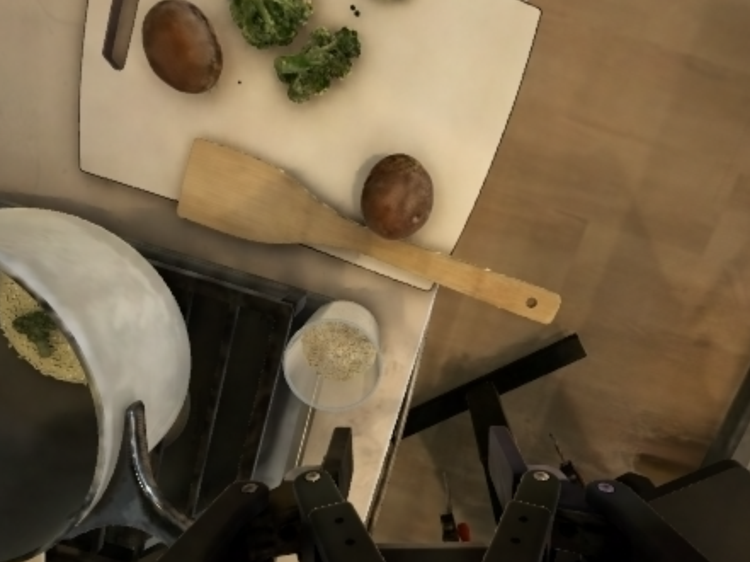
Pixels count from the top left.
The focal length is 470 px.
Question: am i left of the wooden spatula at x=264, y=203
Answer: No.

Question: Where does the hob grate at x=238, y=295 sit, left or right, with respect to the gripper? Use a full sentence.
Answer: Aligning the TCP with the hob grate at x=238, y=295 requires a shift to the left.

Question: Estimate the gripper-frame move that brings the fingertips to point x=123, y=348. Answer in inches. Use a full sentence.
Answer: The hand-frame displacement from the fingertips to point x=123, y=348 is 6in left, 1in up and 3in forward.

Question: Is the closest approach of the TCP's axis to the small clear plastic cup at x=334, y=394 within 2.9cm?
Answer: No.

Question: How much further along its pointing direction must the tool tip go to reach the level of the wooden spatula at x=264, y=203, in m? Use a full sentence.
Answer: Depth-wise, along the approach, the wooden spatula at x=264, y=203 lies in front of the fingers by 0.17m.

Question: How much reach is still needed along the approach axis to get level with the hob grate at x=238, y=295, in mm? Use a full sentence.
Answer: The approach-axis offset between the TCP and the hob grate at x=238, y=295 is 146mm.

